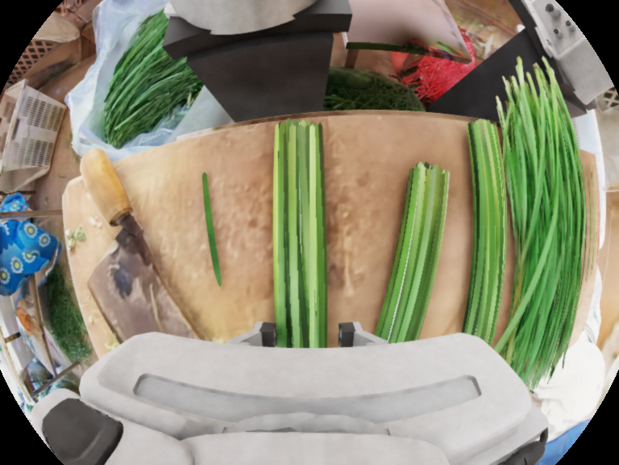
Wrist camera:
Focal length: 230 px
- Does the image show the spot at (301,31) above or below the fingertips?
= above
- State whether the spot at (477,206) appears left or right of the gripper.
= right
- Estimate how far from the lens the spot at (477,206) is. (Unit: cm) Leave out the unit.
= 16
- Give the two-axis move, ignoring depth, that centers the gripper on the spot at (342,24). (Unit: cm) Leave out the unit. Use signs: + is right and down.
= (+3, -26)
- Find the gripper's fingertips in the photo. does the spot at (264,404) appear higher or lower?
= lower
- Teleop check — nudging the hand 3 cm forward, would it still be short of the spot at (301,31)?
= no
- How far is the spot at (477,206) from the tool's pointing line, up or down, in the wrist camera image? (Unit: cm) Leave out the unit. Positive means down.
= -9
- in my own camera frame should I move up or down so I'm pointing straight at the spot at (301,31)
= up
